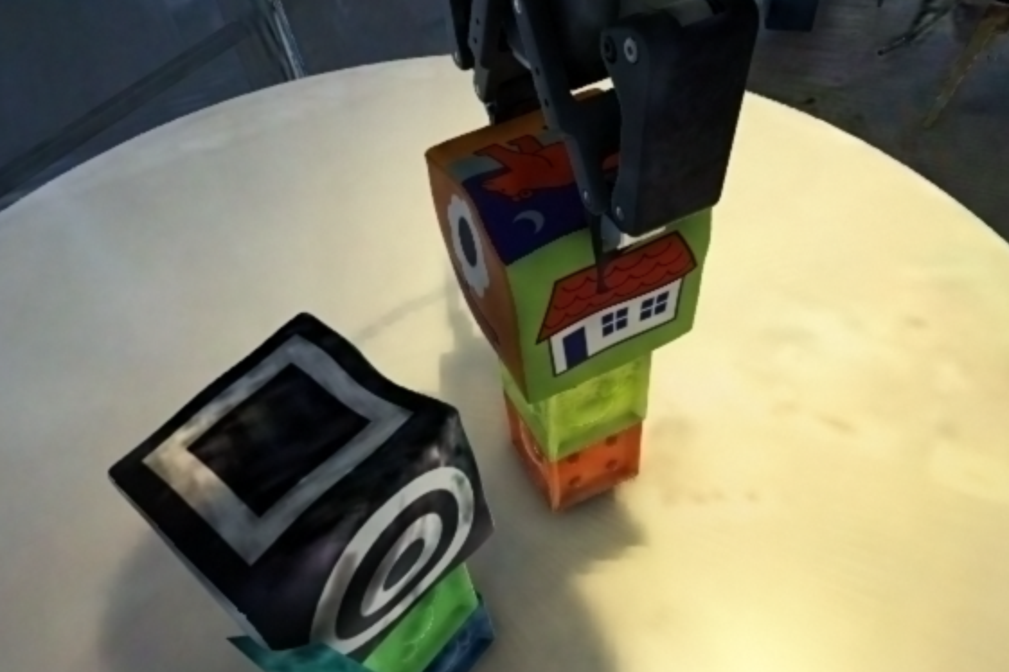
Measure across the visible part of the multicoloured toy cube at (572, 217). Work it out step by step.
Actual size ≈ 10.5 cm
Opposite edges: (527, 113), (634, 360)
Size in the image = √((634 − 527)² + (360 − 113)²) = 269 px
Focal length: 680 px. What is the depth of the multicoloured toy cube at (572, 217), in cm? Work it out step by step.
Distance from the camera = focal length × actual size ÷ size in the image = 680 × 10.5 ÷ 269 = 26.5 cm
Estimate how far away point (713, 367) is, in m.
0.42
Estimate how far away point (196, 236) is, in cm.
59.7
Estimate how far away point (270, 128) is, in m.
0.70
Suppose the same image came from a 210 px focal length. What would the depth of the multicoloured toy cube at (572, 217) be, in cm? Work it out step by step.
Distance from the camera = focal length × actual size ÷ size in the image = 210 × 10.5 ÷ 269 = 8.2 cm
